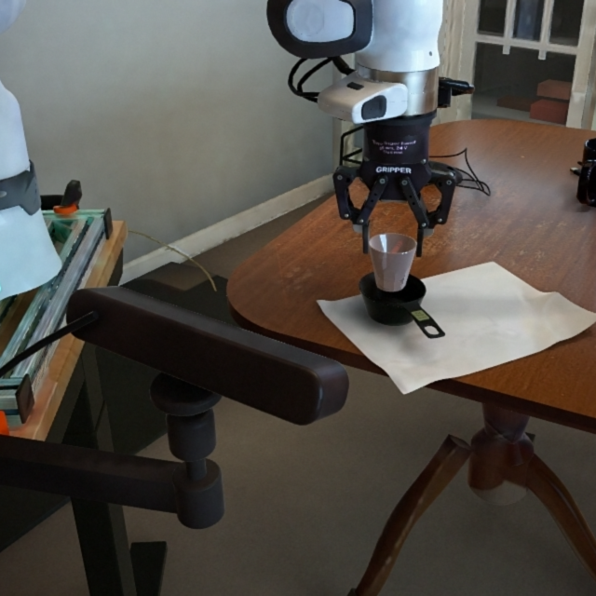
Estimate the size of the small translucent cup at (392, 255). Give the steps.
Physical span ≈ 7.3 cm
Opposite edges: (392, 232), (392, 291)
Span in the image = 291 − 232 = 59 px
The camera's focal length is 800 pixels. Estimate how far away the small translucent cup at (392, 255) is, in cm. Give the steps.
Distance from the camera = focal length × physical span / span in the image = 800 × 7.3 / 59 = 99.0 cm
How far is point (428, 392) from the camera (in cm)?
223.5
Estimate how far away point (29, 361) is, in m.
0.880
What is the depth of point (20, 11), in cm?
94.9
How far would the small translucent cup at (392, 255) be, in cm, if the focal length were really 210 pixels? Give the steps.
Distance from the camera = focal length × physical span / span in the image = 210 × 7.3 / 59 = 26.0 cm
